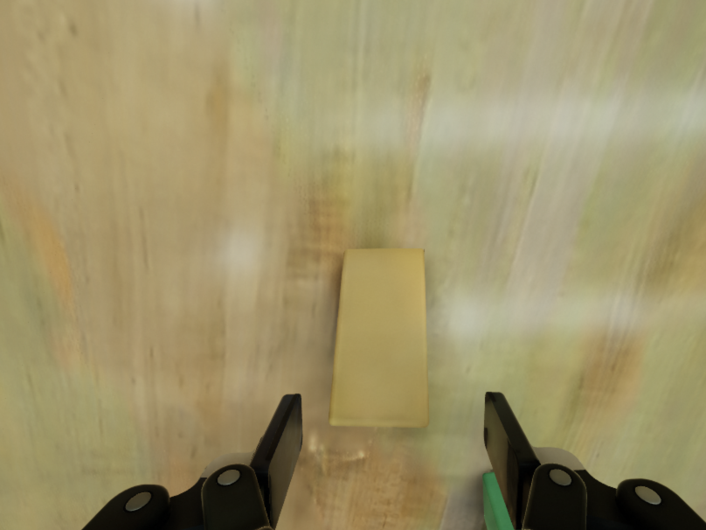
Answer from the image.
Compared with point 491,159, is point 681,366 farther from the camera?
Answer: yes
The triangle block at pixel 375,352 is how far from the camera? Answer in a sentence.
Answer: The camera sees the triangle block at pixel 375,352 at a depth of 0.141 m.
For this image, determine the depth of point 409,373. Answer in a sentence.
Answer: In camera coordinates, point 409,373 has a depth of 0.137 m.
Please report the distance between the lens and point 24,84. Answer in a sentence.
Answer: Point 24,84 appears at a camera distance of 0.149 m.
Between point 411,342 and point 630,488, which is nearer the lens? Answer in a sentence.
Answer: Looking at point 630,488 and point 411,342, what sits nearer the lens is point 630,488.
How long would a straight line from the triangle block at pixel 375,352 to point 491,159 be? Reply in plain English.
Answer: Straight-line distance, the triangle block at pixel 375,352 to point 491,159: 0.094 m.
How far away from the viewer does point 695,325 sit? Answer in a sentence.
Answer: From the viewpoint of this photo, point 695,325 is 0.162 m away.
